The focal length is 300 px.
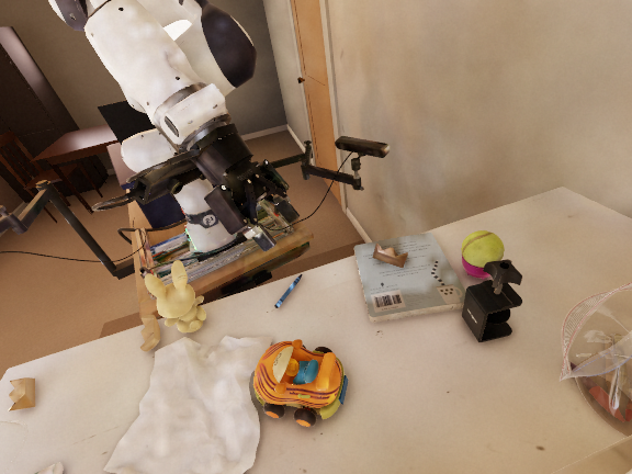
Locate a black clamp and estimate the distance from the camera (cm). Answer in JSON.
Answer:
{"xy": [488, 305], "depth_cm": 38.4}

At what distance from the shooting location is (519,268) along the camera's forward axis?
509 mm

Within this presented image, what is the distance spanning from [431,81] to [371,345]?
95.3 centimetres

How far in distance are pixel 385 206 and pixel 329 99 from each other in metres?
0.965

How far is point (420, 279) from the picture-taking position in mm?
510

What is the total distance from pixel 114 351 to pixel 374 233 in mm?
1721

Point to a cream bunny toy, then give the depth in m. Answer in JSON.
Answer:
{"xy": [176, 296], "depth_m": 0.484}

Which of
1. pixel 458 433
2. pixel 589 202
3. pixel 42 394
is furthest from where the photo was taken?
pixel 589 202

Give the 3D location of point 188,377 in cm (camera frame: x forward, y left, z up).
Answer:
(45.3, 18.8, -20.9)

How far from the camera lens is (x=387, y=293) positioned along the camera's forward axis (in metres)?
0.500

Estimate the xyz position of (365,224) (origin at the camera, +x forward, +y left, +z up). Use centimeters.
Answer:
(220.2, -37.1, 9.1)

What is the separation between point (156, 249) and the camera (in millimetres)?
1104

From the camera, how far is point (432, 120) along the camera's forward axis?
3.531 feet

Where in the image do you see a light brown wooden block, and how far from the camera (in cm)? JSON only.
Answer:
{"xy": [148, 334], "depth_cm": 52.1}

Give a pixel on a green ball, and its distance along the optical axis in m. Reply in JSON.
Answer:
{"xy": [478, 255], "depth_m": 0.467}

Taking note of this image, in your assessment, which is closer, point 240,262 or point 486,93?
point 486,93

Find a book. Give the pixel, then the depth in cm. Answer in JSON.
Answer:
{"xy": [431, 285], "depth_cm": 49.5}

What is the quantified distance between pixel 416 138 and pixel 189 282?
3.314ft

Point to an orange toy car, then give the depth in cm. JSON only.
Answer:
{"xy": [306, 373], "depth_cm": 37.5}

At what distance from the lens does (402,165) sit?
4.593 ft

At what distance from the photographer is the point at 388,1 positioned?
1138mm

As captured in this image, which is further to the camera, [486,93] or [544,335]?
[486,93]

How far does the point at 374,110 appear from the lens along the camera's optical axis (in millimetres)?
1523
